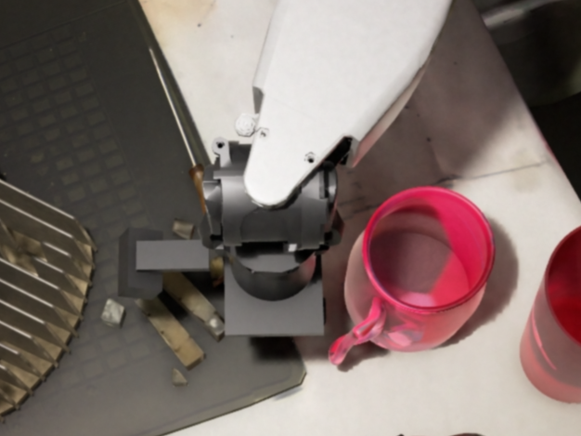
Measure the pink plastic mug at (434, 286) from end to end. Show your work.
Actual span ≈ 10.0 cm
Opposite edges: (347, 267), (482, 297)
Span in pixels = √((482 − 347)² + (297 − 267)²) = 138 px
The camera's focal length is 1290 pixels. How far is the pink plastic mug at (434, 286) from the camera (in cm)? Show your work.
Distance from the camera = focal length × actual span ÷ span in pixels = 1290 × 10.0 ÷ 138 = 93.5 cm
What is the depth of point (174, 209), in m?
1.025
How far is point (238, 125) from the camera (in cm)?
72.1
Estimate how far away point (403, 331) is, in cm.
92.8
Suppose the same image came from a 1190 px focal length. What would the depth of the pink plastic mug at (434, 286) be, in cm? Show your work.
Distance from the camera = focal length × actual span ÷ span in pixels = 1190 × 10.0 ÷ 138 = 86.2 cm
